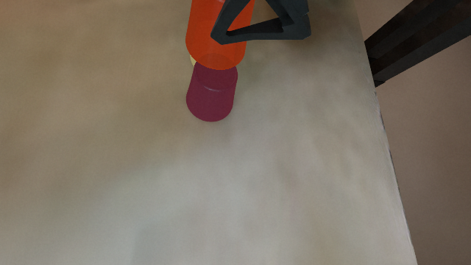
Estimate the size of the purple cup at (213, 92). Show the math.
True size ≈ 6.5 cm
Edge pixels: (188, 88), (233, 96)
Apparent size = √((233 − 188)² + (96 − 88)²) = 46 px
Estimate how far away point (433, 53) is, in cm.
50.9
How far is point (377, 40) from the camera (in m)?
0.602
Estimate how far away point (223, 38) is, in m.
0.163
